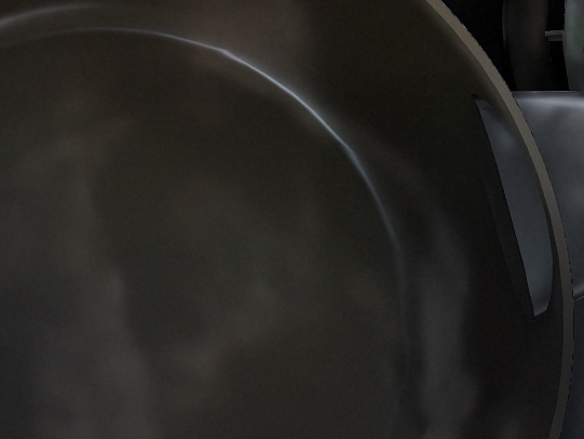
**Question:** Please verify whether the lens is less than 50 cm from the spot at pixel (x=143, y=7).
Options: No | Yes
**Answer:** No

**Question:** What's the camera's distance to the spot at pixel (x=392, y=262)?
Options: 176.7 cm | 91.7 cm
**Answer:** 91.7 cm

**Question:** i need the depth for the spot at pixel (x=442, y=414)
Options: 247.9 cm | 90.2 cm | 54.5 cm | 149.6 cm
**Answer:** 90.2 cm

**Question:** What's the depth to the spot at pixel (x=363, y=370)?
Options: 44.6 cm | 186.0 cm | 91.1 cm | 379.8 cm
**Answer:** 91.1 cm

